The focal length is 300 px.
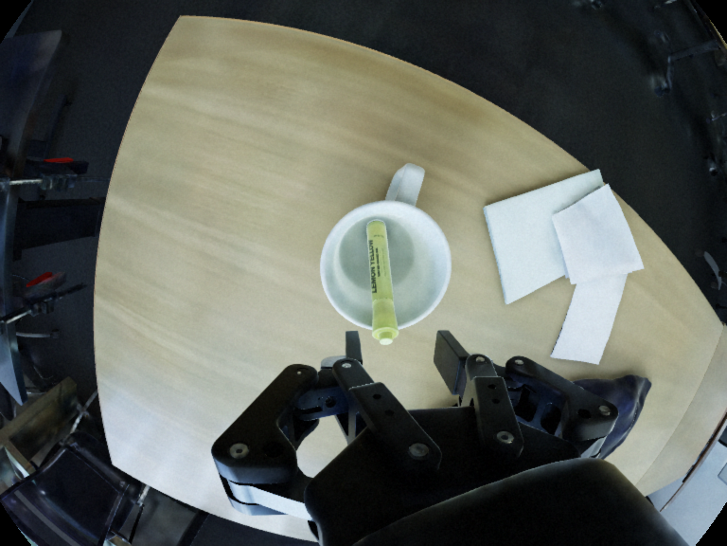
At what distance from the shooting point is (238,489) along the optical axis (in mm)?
62

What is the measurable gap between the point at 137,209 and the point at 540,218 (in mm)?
462

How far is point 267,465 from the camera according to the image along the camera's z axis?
0.204 feet

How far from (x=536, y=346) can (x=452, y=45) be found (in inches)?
44.90

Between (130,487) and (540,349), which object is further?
(130,487)

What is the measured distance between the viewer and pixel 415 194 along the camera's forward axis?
0.684 feet

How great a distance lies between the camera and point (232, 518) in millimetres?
377

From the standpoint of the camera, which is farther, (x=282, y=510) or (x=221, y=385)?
(x=221, y=385)

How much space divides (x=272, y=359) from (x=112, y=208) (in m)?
0.273

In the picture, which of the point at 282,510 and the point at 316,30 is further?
the point at 316,30

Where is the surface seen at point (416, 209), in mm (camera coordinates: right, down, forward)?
(37, -44, 201)

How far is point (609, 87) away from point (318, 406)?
184.2 cm

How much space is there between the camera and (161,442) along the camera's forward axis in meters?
0.333

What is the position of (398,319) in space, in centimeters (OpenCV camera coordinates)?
(2.6, 3.6, 22.3)

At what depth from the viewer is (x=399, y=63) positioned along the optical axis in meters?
0.256

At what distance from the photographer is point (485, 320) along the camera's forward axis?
0.321m

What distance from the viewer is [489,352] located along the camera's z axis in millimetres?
330
